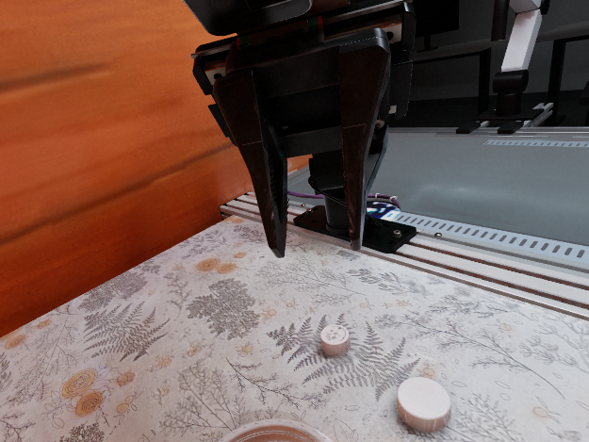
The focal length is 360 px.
the small white bottle cap at (x=340, y=344)_width:
2.8 centimeters.
the small white bottle cap at (x=340, y=344) vs the larger plain white bottle cap at (x=428, y=402) nearer camera:
The larger plain white bottle cap.
the larger plain white bottle cap at (x=428, y=402)–the small white bottle cap at (x=340, y=344) distance:
9.0 centimeters.
